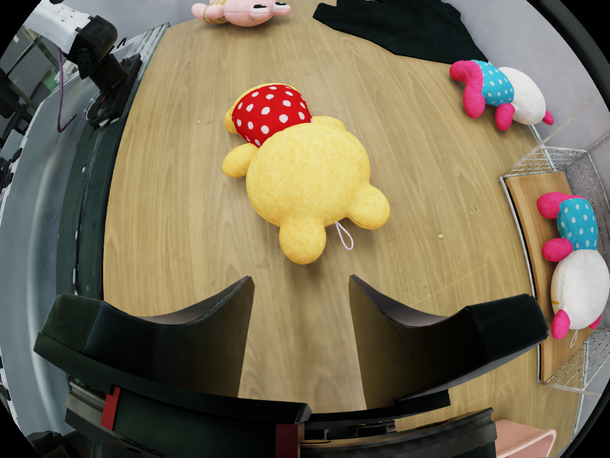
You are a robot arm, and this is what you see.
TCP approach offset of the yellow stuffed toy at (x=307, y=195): 2in
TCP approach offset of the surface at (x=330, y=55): 13in
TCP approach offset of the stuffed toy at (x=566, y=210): 2in
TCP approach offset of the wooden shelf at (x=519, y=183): 5in
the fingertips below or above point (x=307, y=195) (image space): below
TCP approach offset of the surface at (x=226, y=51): 15in
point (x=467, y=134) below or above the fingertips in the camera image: above
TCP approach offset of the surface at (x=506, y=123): 8in
